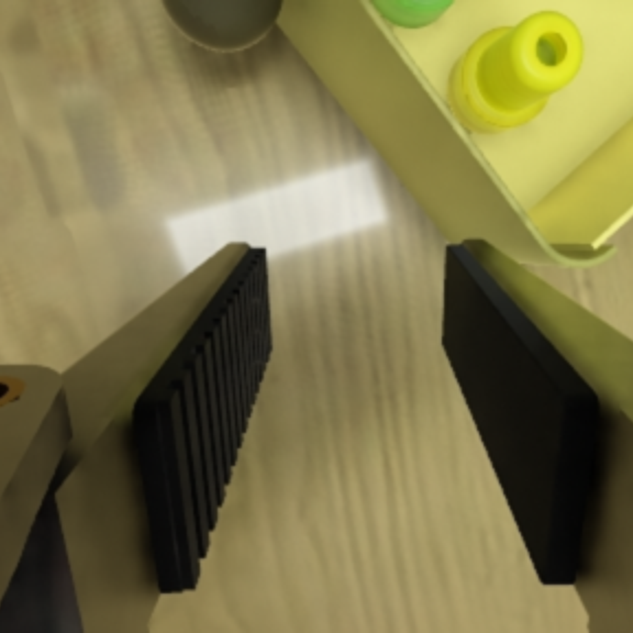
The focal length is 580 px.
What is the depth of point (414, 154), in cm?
14.7
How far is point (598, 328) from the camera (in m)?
0.06
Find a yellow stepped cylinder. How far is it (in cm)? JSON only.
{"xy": [508, 73], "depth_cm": 13.9}
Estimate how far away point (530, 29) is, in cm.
13.4
